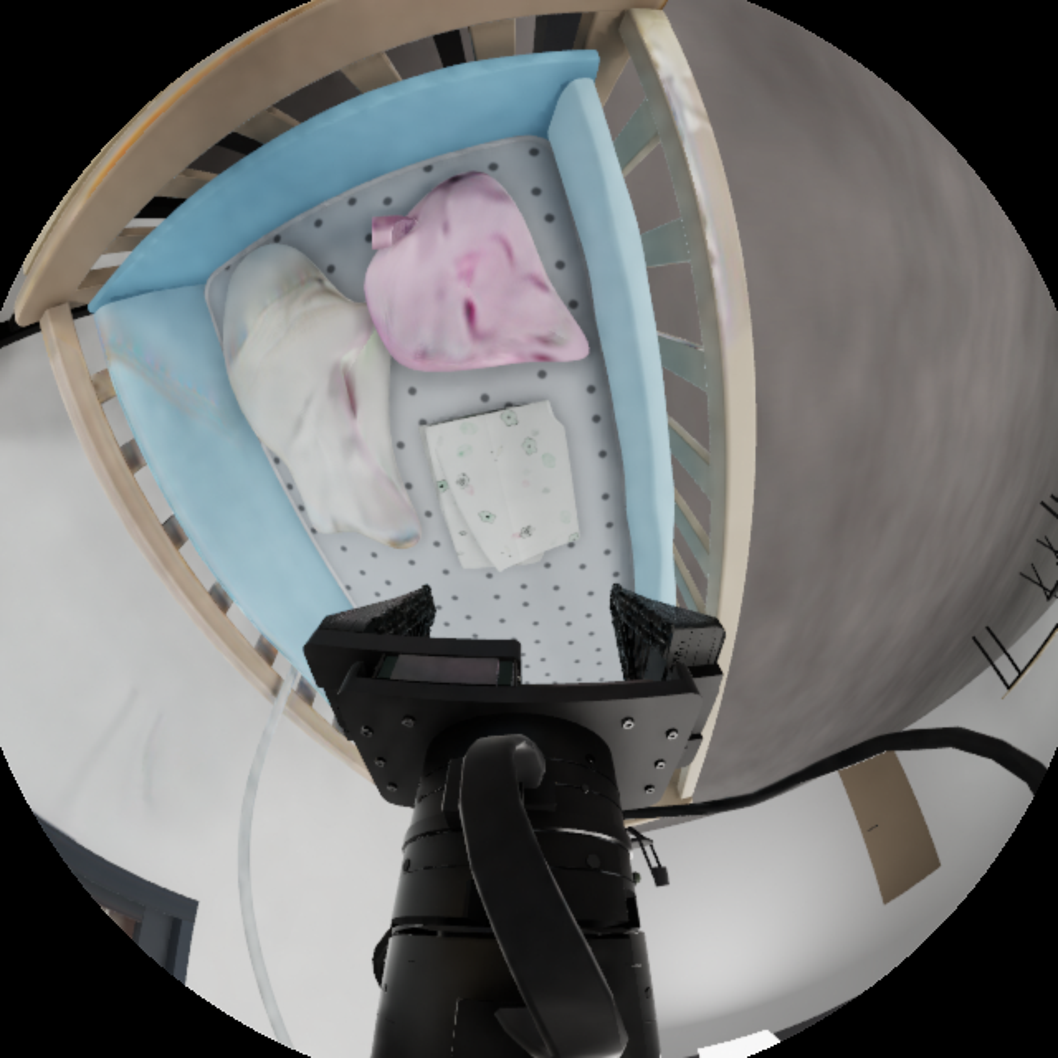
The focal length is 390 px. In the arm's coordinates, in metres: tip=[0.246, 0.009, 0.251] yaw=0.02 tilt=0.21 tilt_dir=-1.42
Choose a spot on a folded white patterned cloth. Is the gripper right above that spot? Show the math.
Folded white patterned cloth: pixel (475, 481)
Going straight down, the gripper lands at: (519, 437)
Offset right in the picture ≈ -0.047 m
Offset up in the picture ≈ -0.046 m
Picture right, in the arm's axes = (cos(yaw), sin(yaw)) = (cos(0.02), sin(0.02)) = (1.000, 0.020)
Picture up, in the arm's axes = (-sin(yaw), cos(yaw)) = (-0.020, 1.000)
Move = offset right · picture right + offset up · picture up = -0.047 · (1.000, 0.020) + (-0.046) · (-0.020, 1.000) = (-0.046, -0.047) m
Target = tip + move = (0.246, 0.009) + (-0.046, -0.047) = (0.200, -0.038) m
Length of the move = √((-0.046)² + (-0.047)²) = 0.066 m
Lined up (within 0.02 m)? 0.066 ≥ 0.02, so no
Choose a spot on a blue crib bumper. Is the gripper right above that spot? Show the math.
Blue crib bumper: pixel (225, 518)
Going straight down, the gripper lands at: (519, 437)
Offset right in the picture ≈ -0.301 m
Offset up in the picture ≈ -0.029 m
Picture right, in the arm's axes = (cos(yaw), sin(yaw)) = (cos(0.02), sin(0.02)) = (1.000, 0.020)
Picture up, in the arm's axes = (-sin(yaw), cos(yaw)) = (-0.020, 1.000)
Move = offset right · picture right + offset up · picture up = -0.301 · (1.000, 0.020) + (-0.029) · (-0.020, 1.000) = (-0.300, -0.035) m
Target = tip + move = (0.246, 0.009) + (-0.300, -0.035) = (-0.054, -0.026) m
Length of the move = √((-0.300)² + (-0.035)²) = 0.302 m
Lined up (within 0.02 m)? 0.302 ≥ 0.02, so no
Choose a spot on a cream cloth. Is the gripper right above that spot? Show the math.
Cream cloth: pixel (341, 438)
Going straight down, the gripper lands at: (519, 437)
Offset right in the picture ≈ -0.177 m
Offset up in the picture ≈ 0.017 m
Picture right, in the arm's axes = (cos(yaw), sin(yaw)) = (cos(0.02), sin(0.02)) = (1.000, 0.020)
Picture up, in the arm's axes = (-sin(yaw), cos(yaw)) = (-0.020, 1.000)
Move = offset right · picture right + offset up · picture up = -0.177 · (1.000, 0.020) + 0.017 · (-0.020, 1.000) = (-0.177, 0.013) m
Target = tip + move = (0.246, 0.009) + (-0.177, 0.013) = (0.069, 0.022) m
Length of the move = √((-0.177)² + 0.013²) = 0.177 m
Lined up (within 0.02 m)? 0.177 ≥ 0.02, so no
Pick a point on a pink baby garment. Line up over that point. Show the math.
Pink baby garment: pixel (468, 247)
Going straight down, the gripper lands at: (519, 437)
Offset right in the picture ≈ -0.041 m
Offset up in the picture ≈ 0.184 m
Picture right, in the arm's axes = (cos(yaw), sin(yaw)) = (cos(0.02), sin(0.02)) = (1.000, 0.020)
Picture up, in the arm's axes = (-sin(yaw), cos(yaw)) = (-0.020, 1.000)
Move = offset right · picture right + offset up · picture up = -0.041 · (1.000, 0.020) + 0.184 · (-0.020, 1.000) = (-0.045, 0.183) m
Target = tip + move = (0.246, 0.009) + (-0.045, 0.183) = (0.201, 0.192) m
Length of the move = √((-0.045)² + 0.183²) = 0.188 m
Already lined up (within 0.02 m)? 0.188 ≥ 0.02, so no
